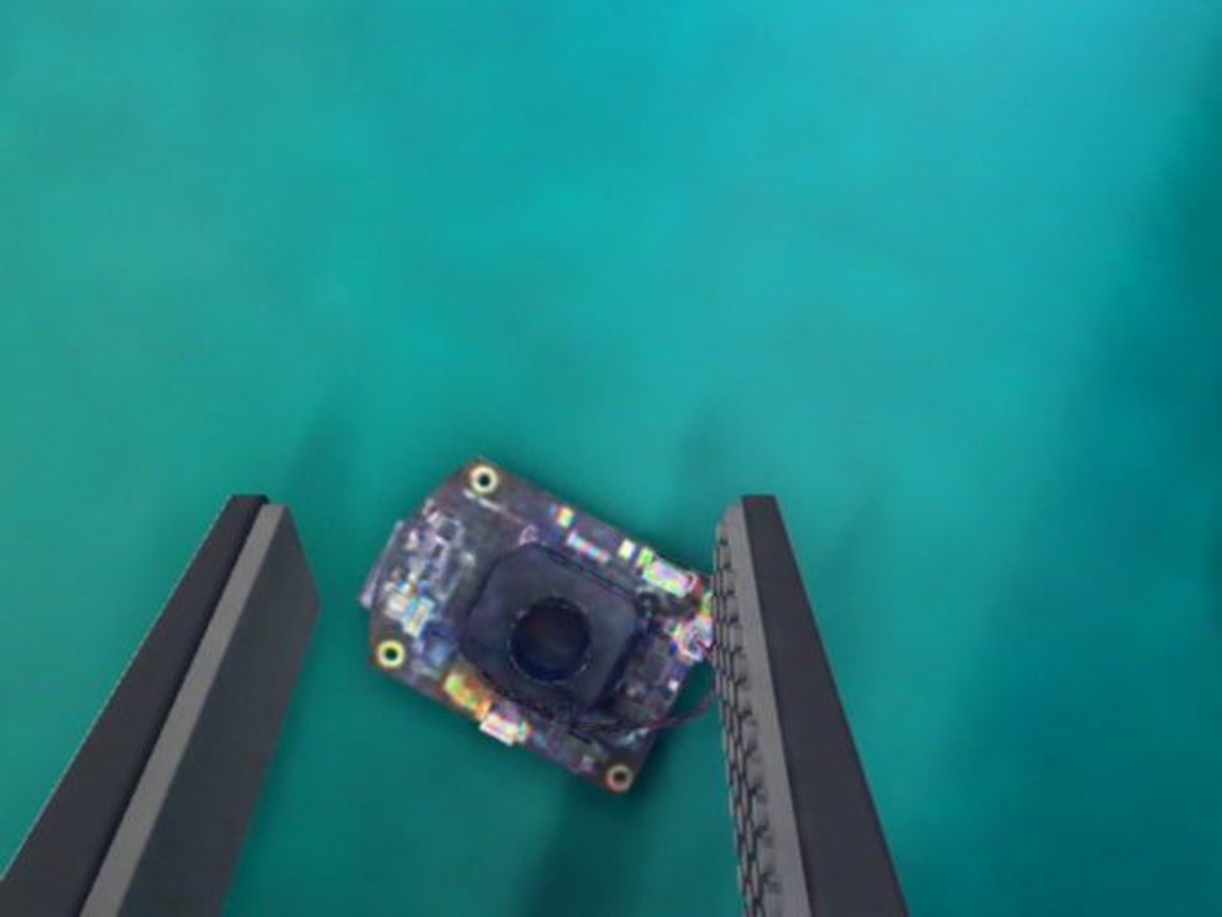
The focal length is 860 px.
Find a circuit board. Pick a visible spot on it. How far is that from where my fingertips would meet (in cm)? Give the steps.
Where the fingertips would meet: at (511, 532), depth ≈ 11.9 cm
Circuit board: at (466, 581), depth ≈ 14.1 cm
Forward = object depth − fingertip depth = 14.1 − 11.9 = 2.2 cm
Right of the fingertips ≈ -1.0 cm
Down from the fingertips ≈ 1.0 cm
Straight-line distance = √(forward² + right² + down²) = √(2.2² + (-1.0)² + 1.0²) = 2.6 cm
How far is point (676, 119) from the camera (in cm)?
14.5
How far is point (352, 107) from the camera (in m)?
0.145
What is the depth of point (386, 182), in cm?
14.5
